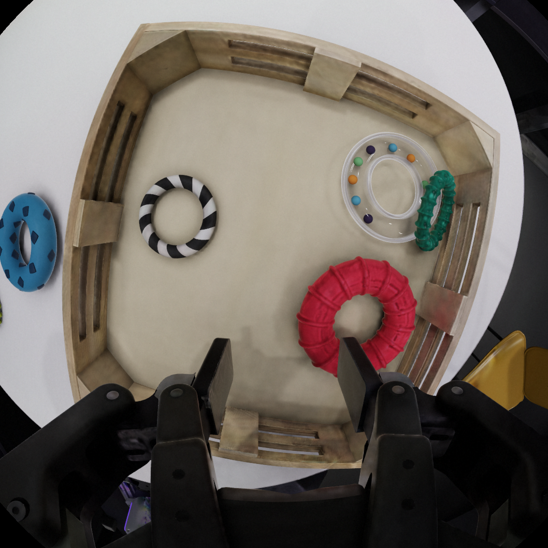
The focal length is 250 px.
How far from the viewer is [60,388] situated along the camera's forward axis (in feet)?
0.670

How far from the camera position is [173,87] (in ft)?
0.500

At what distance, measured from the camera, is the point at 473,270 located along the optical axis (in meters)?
0.138

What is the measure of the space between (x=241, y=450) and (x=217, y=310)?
0.111 m

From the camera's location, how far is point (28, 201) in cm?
14.1

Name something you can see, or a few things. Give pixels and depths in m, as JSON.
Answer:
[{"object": "yellow chair", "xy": [509, 375], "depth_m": 0.578}, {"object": "red ring", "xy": [317, 297], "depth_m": 0.162}, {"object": "dark green ring", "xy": [422, 231], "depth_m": 0.146}, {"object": "blue ring", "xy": [12, 263], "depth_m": 0.153}, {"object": "clear ring", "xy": [367, 161], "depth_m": 0.149}]

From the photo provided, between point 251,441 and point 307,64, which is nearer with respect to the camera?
point 307,64

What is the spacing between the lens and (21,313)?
0.186 m

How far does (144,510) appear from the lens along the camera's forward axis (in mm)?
290

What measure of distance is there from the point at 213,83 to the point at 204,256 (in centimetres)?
13.8

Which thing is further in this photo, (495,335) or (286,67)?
(495,335)

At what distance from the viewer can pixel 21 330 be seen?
0.622 feet

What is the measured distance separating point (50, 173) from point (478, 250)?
371mm

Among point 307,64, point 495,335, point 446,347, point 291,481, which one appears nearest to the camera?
point 307,64

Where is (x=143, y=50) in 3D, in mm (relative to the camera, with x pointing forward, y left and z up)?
(102, 86, 144)

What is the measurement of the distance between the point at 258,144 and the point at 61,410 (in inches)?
15.10

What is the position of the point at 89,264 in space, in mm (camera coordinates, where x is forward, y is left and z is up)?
(147, 133, 6)

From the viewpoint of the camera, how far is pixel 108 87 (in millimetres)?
105
